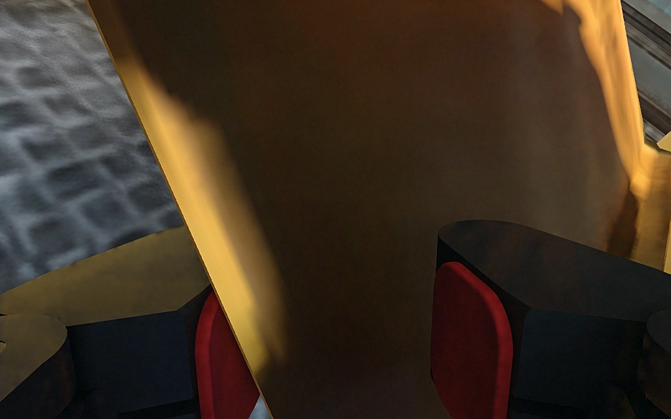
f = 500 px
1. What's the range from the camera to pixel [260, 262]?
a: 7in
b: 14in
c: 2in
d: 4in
d: 4in
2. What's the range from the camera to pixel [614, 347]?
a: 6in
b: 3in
b: 3in
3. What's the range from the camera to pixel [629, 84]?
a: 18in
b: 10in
a: 18in
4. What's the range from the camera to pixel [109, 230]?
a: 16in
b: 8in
b: 8in
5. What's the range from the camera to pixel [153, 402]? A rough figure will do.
3in
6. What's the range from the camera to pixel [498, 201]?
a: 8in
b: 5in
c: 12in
a: 8in
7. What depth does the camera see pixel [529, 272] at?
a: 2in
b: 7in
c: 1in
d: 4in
d: 4in
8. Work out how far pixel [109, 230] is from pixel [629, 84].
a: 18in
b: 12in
a: 18in
